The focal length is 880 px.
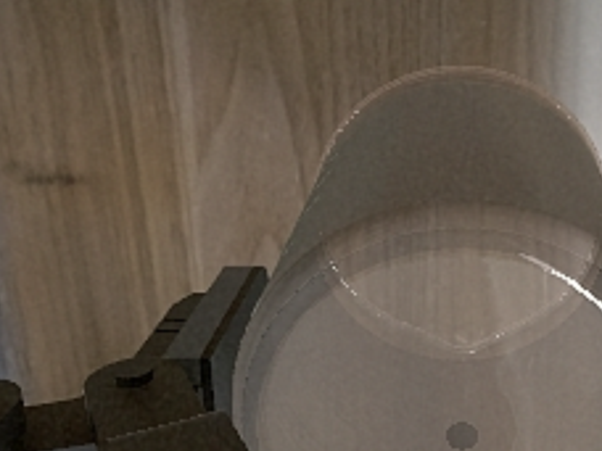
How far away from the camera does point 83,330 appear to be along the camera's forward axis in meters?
0.321

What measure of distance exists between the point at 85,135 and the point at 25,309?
0.227ft

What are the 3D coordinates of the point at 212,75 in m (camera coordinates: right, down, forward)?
(-0.026, -0.047, 0.278)

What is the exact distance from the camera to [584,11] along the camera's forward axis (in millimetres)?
253

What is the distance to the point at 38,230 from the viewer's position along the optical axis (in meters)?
0.308

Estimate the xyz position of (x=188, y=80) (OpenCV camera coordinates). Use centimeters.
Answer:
(-3.4, -4.5, 28.0)

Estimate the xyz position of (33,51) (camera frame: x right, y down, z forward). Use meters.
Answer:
(-0.080, -0.053, 0.284)

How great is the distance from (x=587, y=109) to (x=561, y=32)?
26mm

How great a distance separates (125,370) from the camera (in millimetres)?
115

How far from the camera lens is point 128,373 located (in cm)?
11.4

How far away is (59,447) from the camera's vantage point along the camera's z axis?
4.39 inches

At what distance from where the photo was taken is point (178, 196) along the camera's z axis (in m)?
0.296

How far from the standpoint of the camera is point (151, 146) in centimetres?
29.0

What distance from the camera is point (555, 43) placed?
0.258 meters
